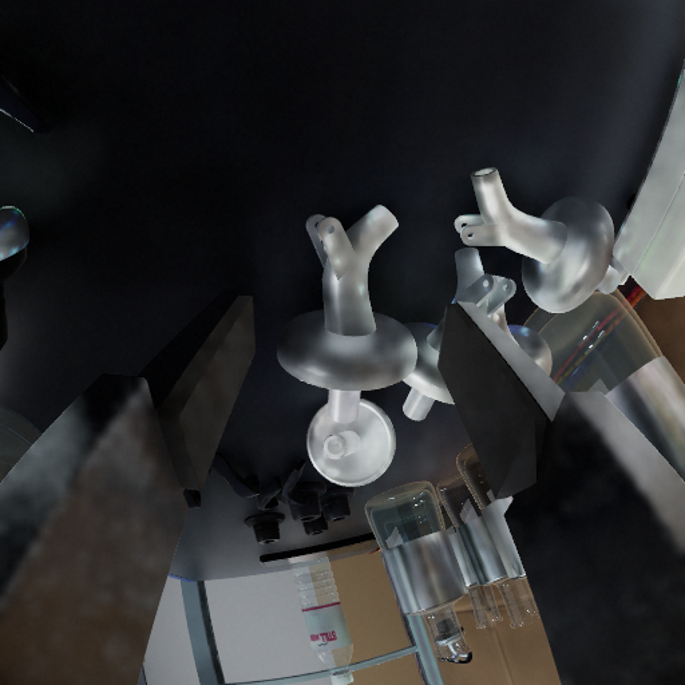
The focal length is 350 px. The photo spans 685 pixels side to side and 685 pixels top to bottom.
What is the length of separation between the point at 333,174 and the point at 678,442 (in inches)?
5.20

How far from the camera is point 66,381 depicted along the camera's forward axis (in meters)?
0.091

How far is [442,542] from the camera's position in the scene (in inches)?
9.27

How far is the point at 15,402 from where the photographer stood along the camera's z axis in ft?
0.295

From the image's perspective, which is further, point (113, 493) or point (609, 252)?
point (609, 252)

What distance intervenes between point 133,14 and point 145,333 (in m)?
0.079

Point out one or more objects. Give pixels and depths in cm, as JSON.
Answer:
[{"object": "pour spout", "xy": [565, 273], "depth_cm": 7.4}, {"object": "glass bottle", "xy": [432, 553], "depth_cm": 22.7}, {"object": "clear plastic water bottle", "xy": [327, 628], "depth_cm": 38.6}, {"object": "black cap", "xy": [293, 498], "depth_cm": 18.8}]

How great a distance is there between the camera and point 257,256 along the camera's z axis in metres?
0.081

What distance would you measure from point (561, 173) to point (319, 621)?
55.6 cm

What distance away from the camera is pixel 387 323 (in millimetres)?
90

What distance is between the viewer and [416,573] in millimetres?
219

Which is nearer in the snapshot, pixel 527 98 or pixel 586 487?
pixel 586 487

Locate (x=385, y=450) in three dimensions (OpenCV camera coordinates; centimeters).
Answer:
(1.6, 4.0, 12.6)

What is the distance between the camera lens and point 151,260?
73 mm

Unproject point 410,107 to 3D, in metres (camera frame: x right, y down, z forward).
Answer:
(0.014, -0.049, 0.062)

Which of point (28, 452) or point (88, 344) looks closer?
point (28, 452)

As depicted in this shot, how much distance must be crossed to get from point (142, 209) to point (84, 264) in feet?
0.070

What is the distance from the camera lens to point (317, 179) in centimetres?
7.0
